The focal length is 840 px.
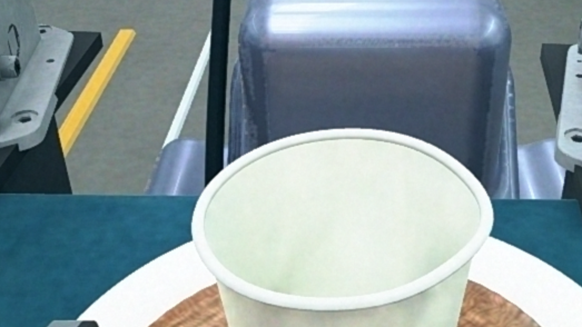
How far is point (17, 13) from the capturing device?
568mm

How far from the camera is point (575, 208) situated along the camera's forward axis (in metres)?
0.453

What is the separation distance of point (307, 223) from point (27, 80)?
0.377m

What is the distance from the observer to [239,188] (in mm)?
230

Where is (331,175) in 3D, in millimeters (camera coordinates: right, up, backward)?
(12, -3, -244)

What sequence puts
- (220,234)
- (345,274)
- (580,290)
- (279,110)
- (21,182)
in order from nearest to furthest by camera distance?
1. (220,234)
2. (345,274)
3. (580,290)
4. (21,182)
5. (279,110)

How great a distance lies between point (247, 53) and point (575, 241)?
293 millimetres

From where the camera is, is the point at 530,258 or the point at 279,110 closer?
the point at 530,258

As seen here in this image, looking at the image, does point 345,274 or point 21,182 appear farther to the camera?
point 21,182

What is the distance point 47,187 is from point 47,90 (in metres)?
0.074

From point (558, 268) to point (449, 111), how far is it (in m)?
0.238

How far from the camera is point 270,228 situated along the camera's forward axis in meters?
0.245

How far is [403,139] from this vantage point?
23.4 cm

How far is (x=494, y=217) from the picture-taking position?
1.475 ft

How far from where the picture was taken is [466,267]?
0.663 feet

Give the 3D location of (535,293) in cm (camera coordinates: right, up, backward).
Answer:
(8.8, -4.7, -29.8)

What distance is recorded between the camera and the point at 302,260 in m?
0.256

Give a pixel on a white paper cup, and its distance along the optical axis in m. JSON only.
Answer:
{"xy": [398, 239], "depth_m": 0.248}
